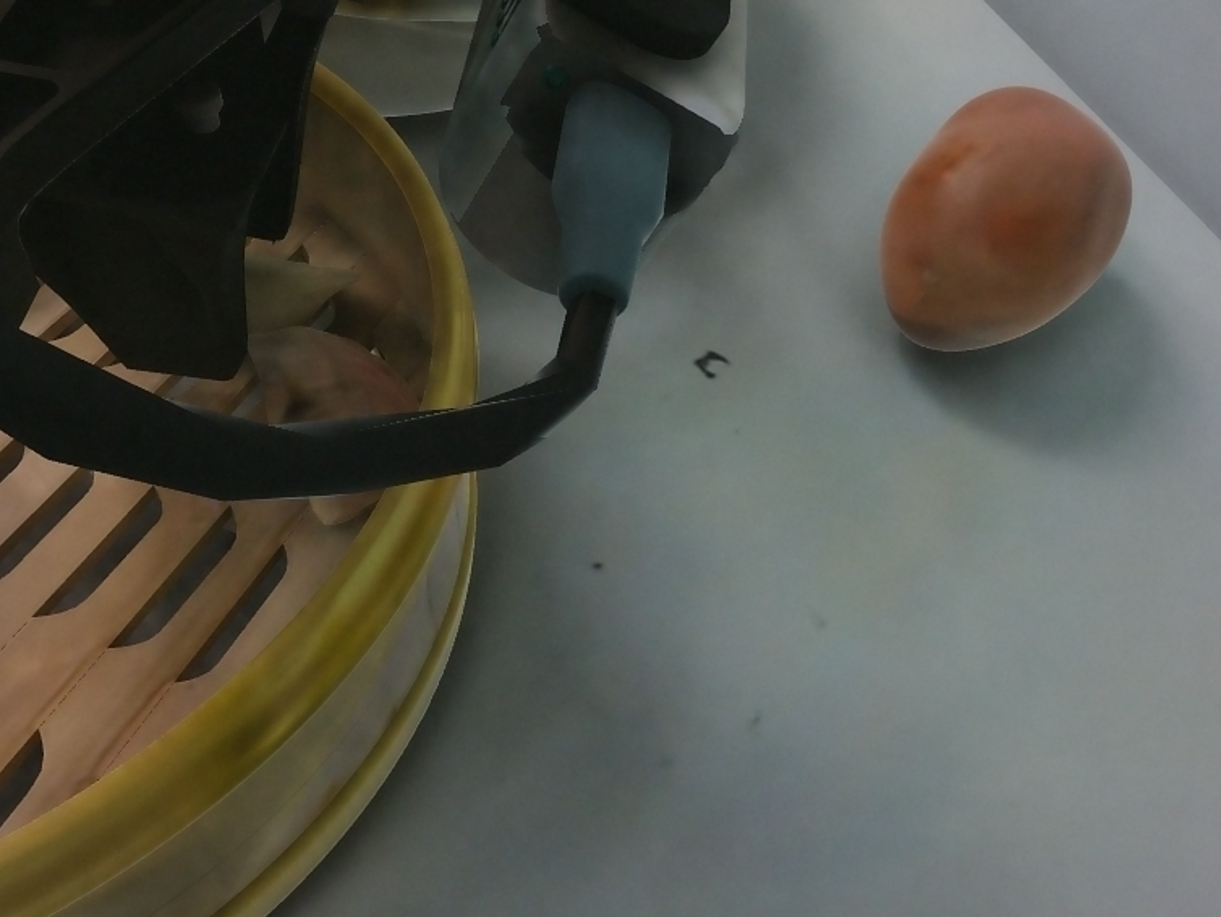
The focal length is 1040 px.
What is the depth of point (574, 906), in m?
0.193
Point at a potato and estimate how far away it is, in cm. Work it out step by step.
Position in the image: (1016, 253)
Endpoints: (911, 341), (1087, 115)
Size in pixels = √((1087 − 911)² + (341 − 115)²) = 286 px
True size ≈ 7.4 cm
Distance from the camera = focal length × true size / size in pixels = 1040 × 7.4 / 286 = 26.9 cm
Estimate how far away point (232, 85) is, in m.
0.203
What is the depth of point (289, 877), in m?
0.177
